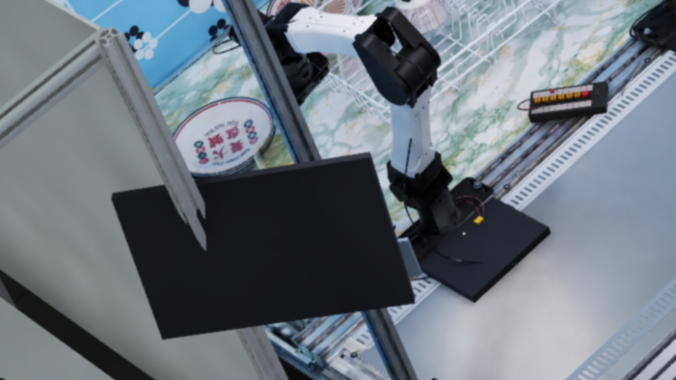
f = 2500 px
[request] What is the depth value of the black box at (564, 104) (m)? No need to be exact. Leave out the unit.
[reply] 4.3
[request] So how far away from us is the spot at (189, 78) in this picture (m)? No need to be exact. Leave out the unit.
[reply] 4.6
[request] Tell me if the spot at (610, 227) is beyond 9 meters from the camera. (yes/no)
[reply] no
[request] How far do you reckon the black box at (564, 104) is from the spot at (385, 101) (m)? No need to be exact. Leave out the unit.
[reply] 0.4
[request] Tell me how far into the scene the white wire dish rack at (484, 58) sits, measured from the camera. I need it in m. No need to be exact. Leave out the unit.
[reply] 4.3
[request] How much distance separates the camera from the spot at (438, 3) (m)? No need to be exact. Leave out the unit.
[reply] 4.3
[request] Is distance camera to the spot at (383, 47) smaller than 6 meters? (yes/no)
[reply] yes
